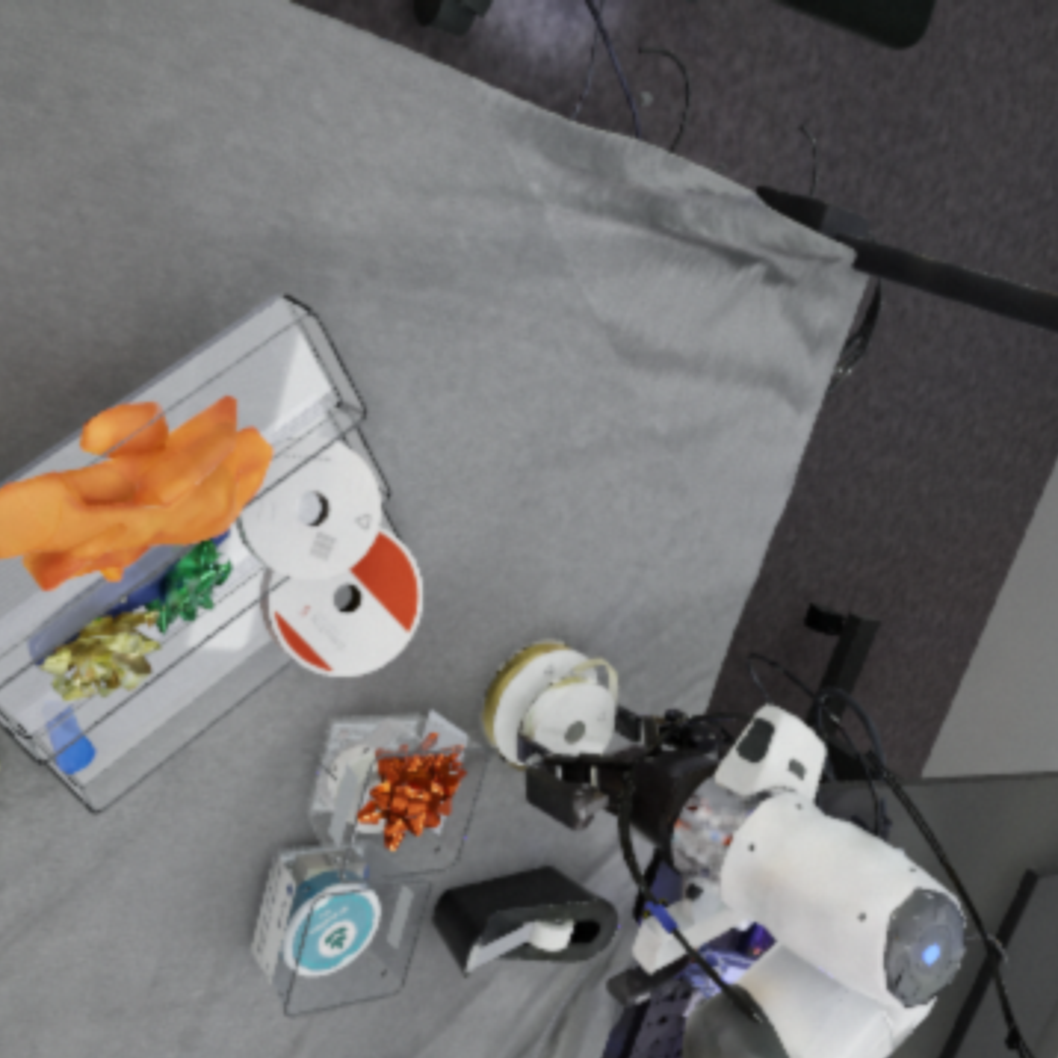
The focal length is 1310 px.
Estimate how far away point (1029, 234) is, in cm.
241.3
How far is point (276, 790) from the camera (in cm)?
91.6
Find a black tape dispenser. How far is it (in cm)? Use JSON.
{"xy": [480, 929], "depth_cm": 101.7}
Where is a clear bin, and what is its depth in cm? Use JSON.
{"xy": [362, 737], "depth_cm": 88.4}
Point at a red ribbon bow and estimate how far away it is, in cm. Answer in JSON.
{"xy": [400, 775], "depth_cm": 88.3}
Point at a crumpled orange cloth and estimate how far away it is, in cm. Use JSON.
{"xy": [205, 450], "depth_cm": 64.4}
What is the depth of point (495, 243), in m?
0.843
